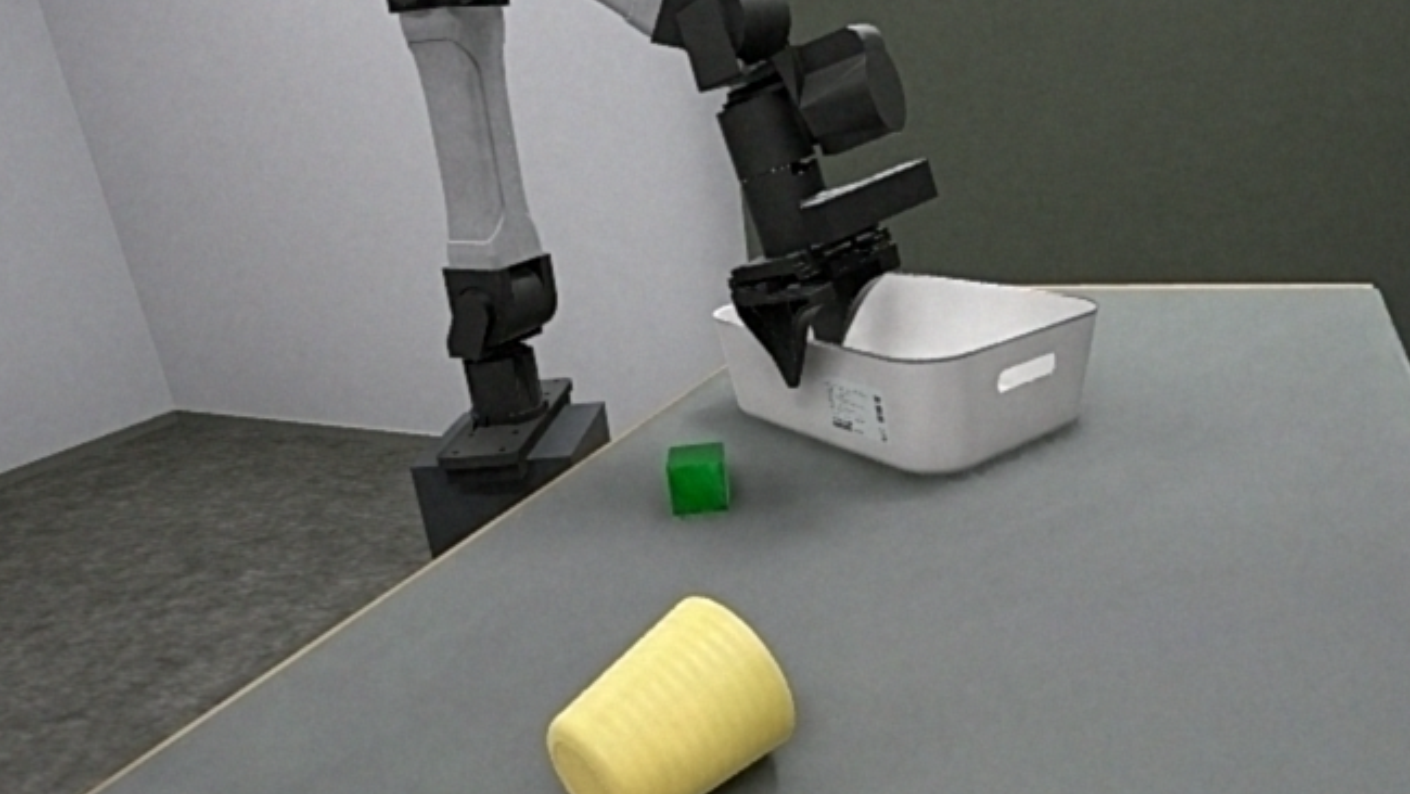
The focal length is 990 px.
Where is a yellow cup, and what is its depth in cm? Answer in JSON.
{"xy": [621, 762], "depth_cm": 37.9}
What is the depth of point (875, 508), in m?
0.678
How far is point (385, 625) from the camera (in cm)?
59.3
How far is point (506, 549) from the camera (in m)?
0.674
